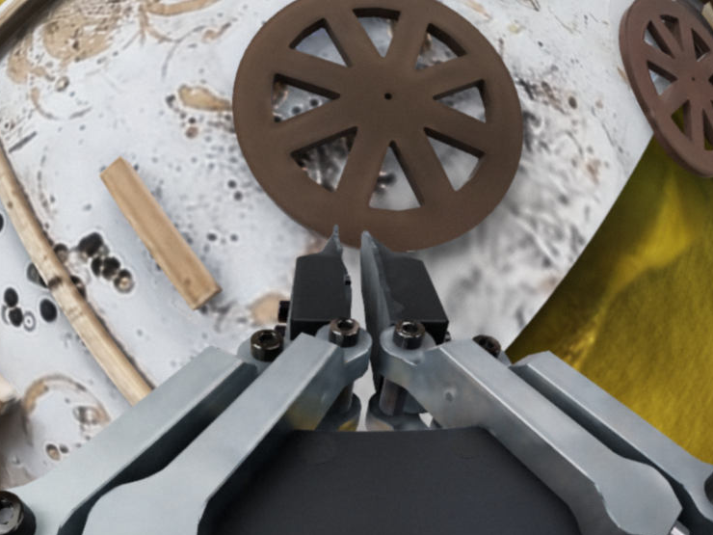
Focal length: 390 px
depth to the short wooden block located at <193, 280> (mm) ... 136
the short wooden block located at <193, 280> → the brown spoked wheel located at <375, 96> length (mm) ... 104
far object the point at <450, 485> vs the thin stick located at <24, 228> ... thin stick located at <24, 228>
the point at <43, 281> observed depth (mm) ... 137
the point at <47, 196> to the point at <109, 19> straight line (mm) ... 98
